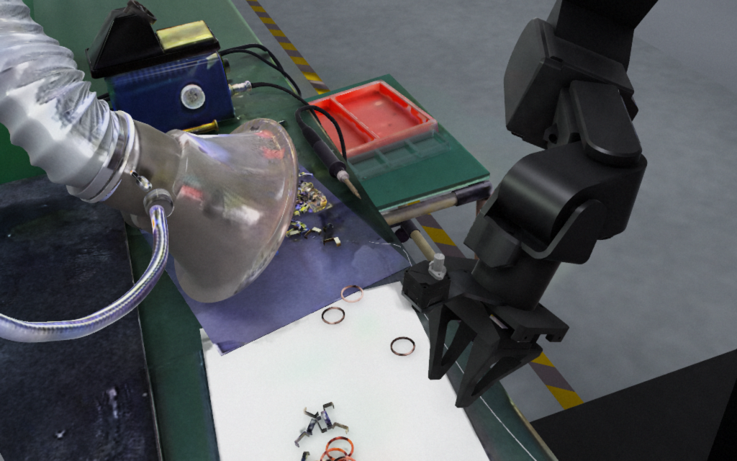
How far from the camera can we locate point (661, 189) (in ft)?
7.482

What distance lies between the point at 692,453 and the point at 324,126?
3.286ft

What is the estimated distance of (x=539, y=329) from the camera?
0.549 meters

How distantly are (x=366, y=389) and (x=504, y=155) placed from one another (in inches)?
75.36

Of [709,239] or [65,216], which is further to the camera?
[709,239]

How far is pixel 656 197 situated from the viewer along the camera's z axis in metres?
2.251

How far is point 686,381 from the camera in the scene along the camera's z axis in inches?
54.56

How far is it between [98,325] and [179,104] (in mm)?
555

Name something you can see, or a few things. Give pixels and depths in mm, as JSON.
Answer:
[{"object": "fume hood funnel", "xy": [228, 178], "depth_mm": 699}, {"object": "thin flexible hose", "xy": [158, 260], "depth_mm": 627}, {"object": "clear tray", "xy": [361, 162], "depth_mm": 1572}, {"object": "iron holder", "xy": [114, 52], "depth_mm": 988}, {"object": "yellow sponge", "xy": [172, 34], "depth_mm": 1043}]

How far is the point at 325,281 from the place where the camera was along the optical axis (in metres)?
0.787

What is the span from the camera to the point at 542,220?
21.16 inches

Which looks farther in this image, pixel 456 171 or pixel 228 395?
pixel 456 171

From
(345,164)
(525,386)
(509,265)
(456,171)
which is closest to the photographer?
(509,265)

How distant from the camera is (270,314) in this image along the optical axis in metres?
0.753

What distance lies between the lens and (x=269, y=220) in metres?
0.707

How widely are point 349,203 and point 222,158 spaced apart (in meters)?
0.227

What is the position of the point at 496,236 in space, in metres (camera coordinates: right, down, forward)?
(0.097, 0.005, 0.556)

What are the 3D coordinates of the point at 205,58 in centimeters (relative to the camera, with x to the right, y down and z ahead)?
(-22.3, -23.5, 101.5)
